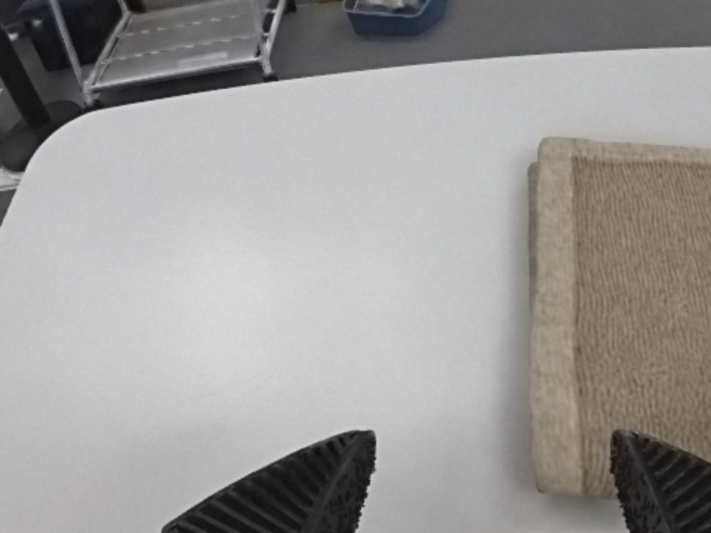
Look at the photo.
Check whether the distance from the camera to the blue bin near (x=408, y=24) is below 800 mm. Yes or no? no
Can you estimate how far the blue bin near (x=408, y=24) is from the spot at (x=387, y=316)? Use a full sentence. A string stretched from the spot at (x=387, y=316) to the blue bin near (x=408, y=24) would measure 1618 mm.
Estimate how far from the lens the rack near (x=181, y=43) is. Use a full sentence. Seen from the camera, the rack near (x=181, y=43) lies at a depth of 1805 mm.
